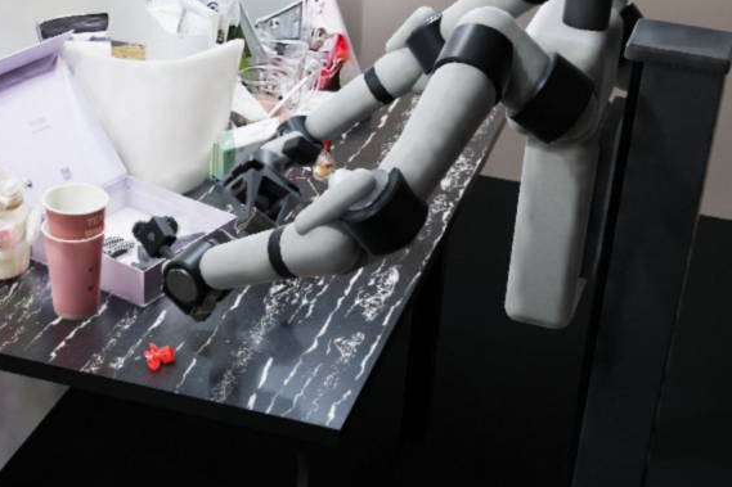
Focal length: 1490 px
What would you say the width of the printed pink paper cup seen at (x=76, y=213) is?
Answer:
8 centimetres
Camera-to-printed pink paper cup seen at (x=76, y=213) range?
Answer:
202 centimetres
Find the distance between the pink paper cup seen at (x=77, y=282) and the camera.
Answer:
209 centimetres
Tell me the distance from the viewpoint to the cream bottle seen at (x=5, y=249).
Answer:
217 centimetres
Estimate the distance between the camera and the white curved panel.
Answer:
236 centimetres
